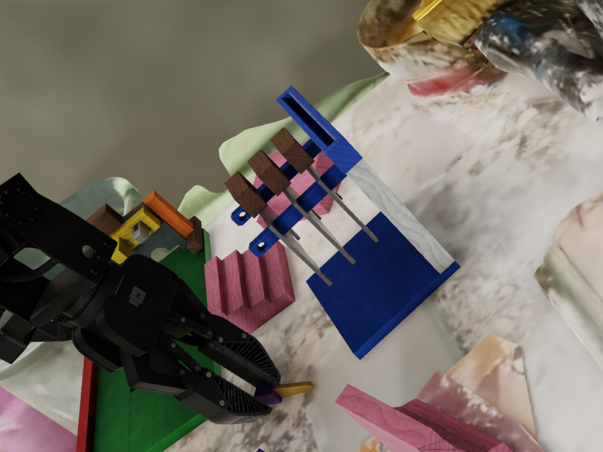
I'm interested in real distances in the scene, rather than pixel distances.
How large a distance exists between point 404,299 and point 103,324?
23.6cm

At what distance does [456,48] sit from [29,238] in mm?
430

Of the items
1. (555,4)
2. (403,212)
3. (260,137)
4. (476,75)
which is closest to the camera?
(403,212)

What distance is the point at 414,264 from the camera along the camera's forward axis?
2.664ft

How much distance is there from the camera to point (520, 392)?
2.157 feet

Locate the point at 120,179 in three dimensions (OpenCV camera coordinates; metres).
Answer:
(-0.383, -0.099, 2.102)

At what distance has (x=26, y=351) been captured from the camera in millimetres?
1850

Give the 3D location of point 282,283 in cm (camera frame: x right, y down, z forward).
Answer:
(-1.7, 5.3, 91.3)

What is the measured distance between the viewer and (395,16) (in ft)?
3.360

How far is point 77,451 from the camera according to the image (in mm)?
947

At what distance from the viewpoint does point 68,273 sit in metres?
0.751

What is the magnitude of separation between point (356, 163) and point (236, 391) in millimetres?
212

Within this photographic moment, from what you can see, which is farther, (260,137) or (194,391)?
(260,137)

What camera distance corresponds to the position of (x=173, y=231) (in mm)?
1071

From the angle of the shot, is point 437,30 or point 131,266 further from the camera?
point 437,30

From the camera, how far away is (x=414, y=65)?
923 millimetres

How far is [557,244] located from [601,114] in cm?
12.1

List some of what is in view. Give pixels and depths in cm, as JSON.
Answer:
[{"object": "ovolo knife", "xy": [291, 151], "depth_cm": 75.4}, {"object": "rack", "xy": [396, 257], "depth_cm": 83.4}]
